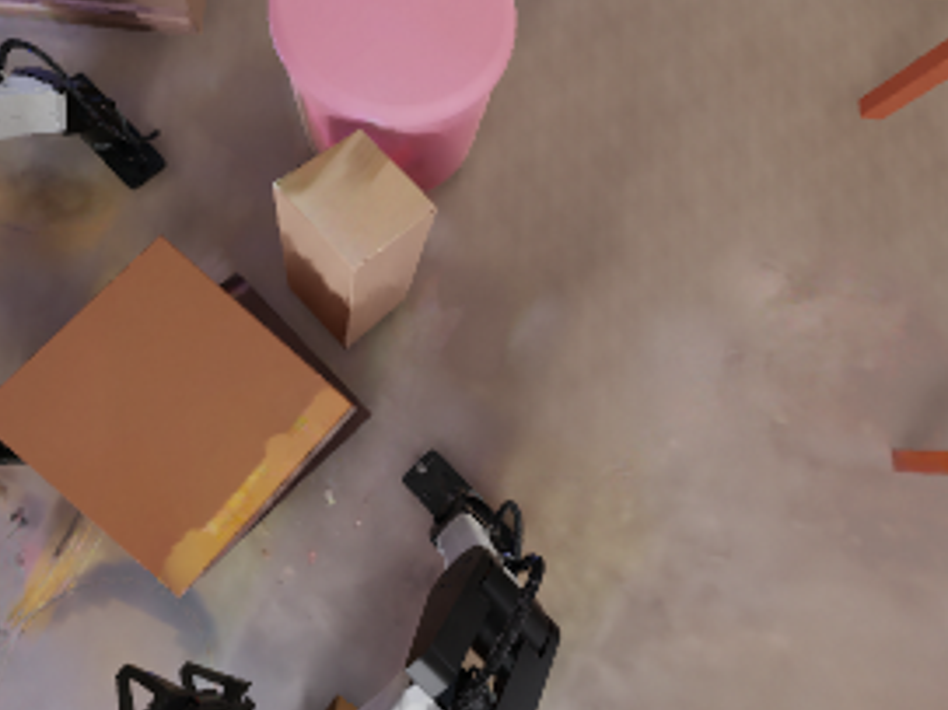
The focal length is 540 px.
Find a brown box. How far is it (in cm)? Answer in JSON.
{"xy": [138, 417], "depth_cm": 58.6}
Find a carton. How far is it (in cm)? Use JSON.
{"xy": [341, 232], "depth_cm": 59.5}
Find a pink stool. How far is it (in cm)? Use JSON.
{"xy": [439, 5], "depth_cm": 67.4}
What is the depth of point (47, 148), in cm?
84.6
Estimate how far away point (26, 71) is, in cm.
68.9
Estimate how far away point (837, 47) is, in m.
1.022
